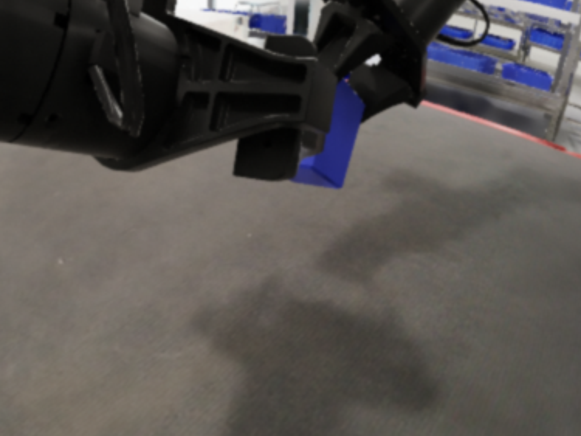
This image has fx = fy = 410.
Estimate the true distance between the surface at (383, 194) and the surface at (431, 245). 96 millimetres
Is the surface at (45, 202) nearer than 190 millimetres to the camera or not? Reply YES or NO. NO
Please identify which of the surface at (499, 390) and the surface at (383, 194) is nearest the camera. The surface at (499, 390)
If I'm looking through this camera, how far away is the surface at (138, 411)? 242 millimetres
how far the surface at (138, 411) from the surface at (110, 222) 219 millimetres
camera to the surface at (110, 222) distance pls 404 millimetres
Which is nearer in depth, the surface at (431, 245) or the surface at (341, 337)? The surface at (341, 337)
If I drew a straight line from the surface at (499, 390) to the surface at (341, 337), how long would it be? 122 millimetres
